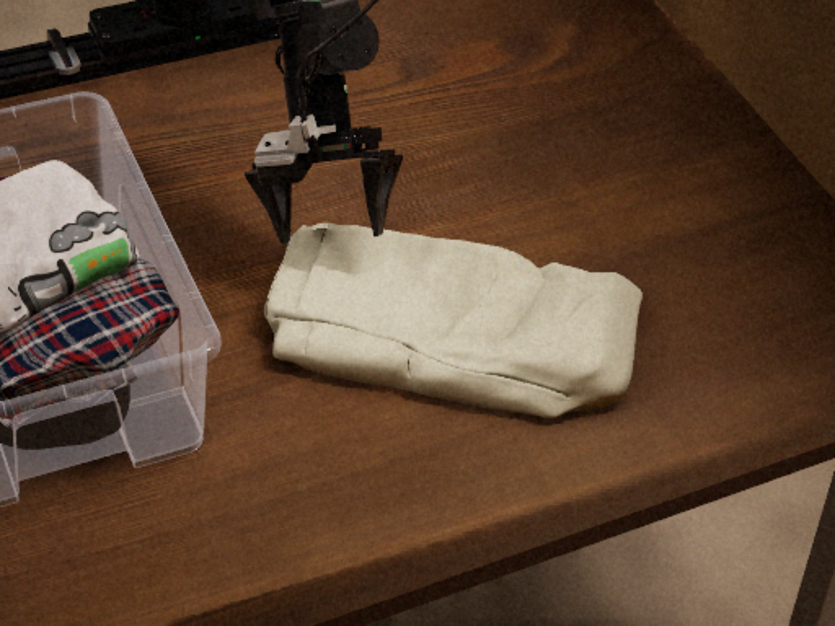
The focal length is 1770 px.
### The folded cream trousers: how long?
0.35 m

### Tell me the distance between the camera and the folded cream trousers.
1.65 m

